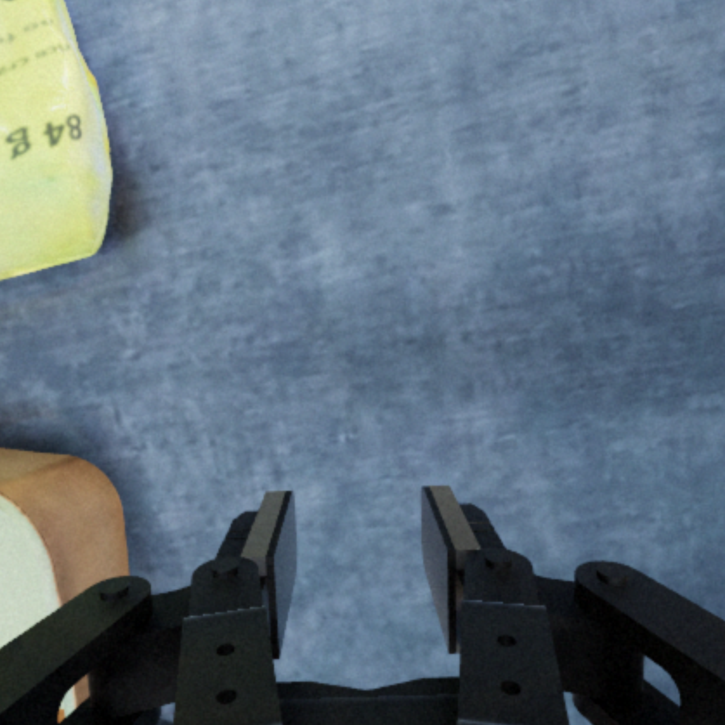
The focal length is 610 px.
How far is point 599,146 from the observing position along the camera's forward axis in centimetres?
21.0

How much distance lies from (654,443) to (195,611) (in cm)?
19.0

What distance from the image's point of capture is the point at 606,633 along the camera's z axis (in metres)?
0.103

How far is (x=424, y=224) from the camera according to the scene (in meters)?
0.230

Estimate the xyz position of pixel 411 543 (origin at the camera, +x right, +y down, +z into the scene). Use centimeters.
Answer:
(2.1, 7.8, 26.5)

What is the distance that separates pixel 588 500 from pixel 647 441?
0.032 m

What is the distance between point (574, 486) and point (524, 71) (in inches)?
6.11

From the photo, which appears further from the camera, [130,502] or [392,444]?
[130,502]

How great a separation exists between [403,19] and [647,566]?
226 millimetres

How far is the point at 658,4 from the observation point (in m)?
0.196

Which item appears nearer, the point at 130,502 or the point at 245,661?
the point at 245,661

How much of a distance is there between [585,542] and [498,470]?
44 mm

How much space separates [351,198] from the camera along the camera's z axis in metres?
0.234

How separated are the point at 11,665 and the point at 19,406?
0.243m

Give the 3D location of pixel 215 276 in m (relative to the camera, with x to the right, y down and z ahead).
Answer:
(-0.062, -0.037, 0.256)

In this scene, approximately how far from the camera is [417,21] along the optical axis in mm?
213

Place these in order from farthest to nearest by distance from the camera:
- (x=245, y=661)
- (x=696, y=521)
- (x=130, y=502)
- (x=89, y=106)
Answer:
(x=130, y=502), (x=696, y=521), (x=89, y=106), (x=245, y=661)

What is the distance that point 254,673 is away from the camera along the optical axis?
77 mm

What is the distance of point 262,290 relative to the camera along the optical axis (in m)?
0.252

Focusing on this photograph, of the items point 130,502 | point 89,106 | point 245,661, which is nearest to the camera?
point 245,661

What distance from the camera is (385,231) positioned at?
0.234 metres

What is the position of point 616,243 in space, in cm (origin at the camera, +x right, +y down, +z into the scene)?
(9.0, -4.2, 21.7)
